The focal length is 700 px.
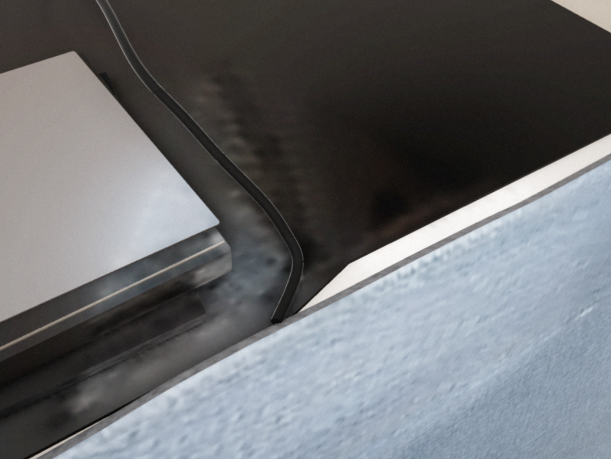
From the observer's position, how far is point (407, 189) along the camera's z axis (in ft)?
0.889

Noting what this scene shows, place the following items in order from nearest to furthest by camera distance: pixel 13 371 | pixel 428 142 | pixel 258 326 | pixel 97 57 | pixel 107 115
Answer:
pixel 13 371 → pixel 258 326 → pixel 107 115 → pixel 428 142 → pixel 97 57

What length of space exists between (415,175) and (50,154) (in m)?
0.138

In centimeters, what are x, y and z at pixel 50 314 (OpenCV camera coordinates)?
(-7.6, 2.5, 20.7)

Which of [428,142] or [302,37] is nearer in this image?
[428,142]

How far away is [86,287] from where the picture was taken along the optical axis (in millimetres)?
215

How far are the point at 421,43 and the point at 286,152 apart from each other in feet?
0.336

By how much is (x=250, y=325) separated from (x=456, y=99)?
5.83 inches

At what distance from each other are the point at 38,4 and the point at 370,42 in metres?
0.167

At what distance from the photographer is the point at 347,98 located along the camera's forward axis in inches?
12.12

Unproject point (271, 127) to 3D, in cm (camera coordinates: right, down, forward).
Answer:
(-1.4, -4.2, 29.3)

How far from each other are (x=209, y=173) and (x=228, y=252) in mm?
56

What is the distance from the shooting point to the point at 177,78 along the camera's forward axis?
313 millimetres

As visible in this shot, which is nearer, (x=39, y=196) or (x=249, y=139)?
(x=39, y=196)

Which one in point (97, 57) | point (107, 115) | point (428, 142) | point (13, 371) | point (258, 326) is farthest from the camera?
point (97, 57)

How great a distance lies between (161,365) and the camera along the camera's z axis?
0.215 metres

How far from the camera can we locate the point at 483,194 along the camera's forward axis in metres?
0.271

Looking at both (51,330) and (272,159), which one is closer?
(51,330)

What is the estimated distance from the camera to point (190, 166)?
27.5 centimetres

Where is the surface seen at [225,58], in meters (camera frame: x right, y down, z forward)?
(-0.037, -0.079, 0.325)

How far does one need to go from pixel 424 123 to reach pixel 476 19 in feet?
0.296

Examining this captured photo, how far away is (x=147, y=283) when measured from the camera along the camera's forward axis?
0.217 metres

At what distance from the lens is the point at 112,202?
0.781 feet
